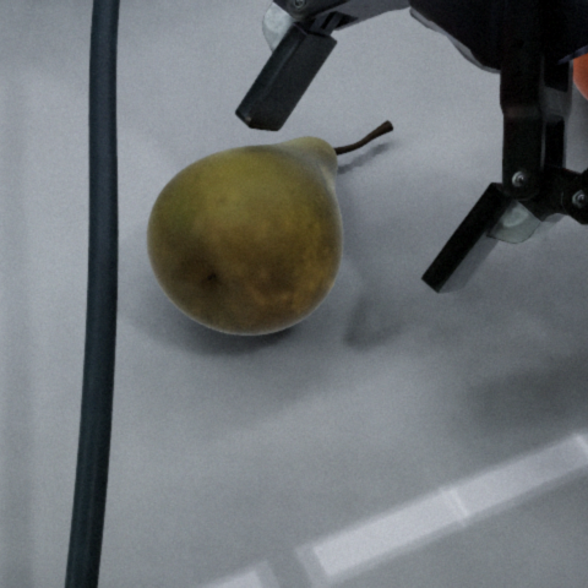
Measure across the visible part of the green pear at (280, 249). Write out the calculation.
True span ≈ 6.3 cm
Endpoints: (262, 144), (293, 324)
Apparent span = √((293 − 262)² + (324 − 144)²) = 183 px
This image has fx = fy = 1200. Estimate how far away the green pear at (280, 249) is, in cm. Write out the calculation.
Distance from the camera = focal length × true span ÷ apparent span = 1200 × 6.3 ÷ 183 = 41.3 cm
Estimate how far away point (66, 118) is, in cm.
50.2
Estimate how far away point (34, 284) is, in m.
0.440
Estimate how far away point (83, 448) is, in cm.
30.5
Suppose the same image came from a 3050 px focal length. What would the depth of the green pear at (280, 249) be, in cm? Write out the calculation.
Distance from the camera = focal length × true span ÷ apparent span = 3050 × 6.3 ÷ 183 = 105.0 cm
